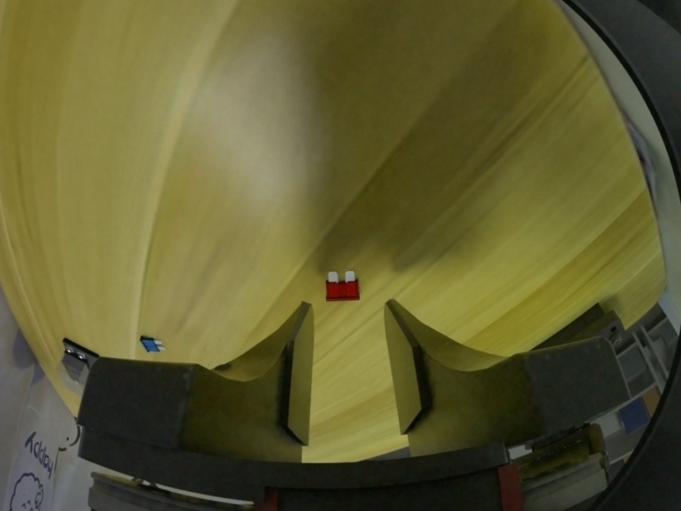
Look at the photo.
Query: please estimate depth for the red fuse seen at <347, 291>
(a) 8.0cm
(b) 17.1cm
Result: (b)
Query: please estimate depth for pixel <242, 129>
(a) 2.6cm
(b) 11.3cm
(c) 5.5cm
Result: (b)
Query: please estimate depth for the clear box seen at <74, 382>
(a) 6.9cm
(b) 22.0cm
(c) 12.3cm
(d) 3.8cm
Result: (b)
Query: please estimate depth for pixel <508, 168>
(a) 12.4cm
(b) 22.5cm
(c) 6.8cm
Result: (a)
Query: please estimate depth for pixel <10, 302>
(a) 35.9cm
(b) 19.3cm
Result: (b)
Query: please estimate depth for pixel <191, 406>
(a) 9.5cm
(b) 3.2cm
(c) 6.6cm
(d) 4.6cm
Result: (b)
